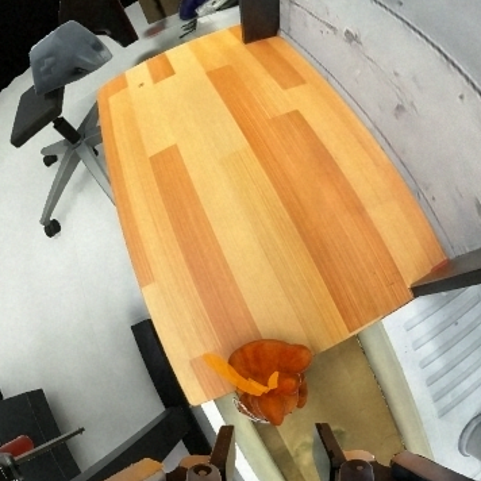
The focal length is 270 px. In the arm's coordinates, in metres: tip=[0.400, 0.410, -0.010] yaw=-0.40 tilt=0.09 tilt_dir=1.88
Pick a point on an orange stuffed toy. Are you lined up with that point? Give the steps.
Orange stuffed toy: pixel (280, 391)
Spot straight below the gripper: (274, 420)
Gap right in the image ≈ 0.003 m
Gap up in the image ≈ 0.016 m
Image right, in the arm's axes = (cos(yaw), sin(yaw)) = (cos(-0.40), sin(-0.40)) = (0.921, -0.389)
Image up, in the arm's axes = (-sin(yaw), cos(yaw)) = (0.389, 0.921)
Move = gap right · image right + gap up · image up = 0.003 · (0.921, -0.389) + 0.016 · (0.389, 0.921) = (0.009, 0.014) m
Target = tip + move = (0.400, 0.410) + (0.009, 0.014) = (0.409, 0.424) m
Distance to move = √(0.009² + 0.014²) = 0.017 m
Lined up (within 0.02 m)? 0.017 < 0.02, so yes
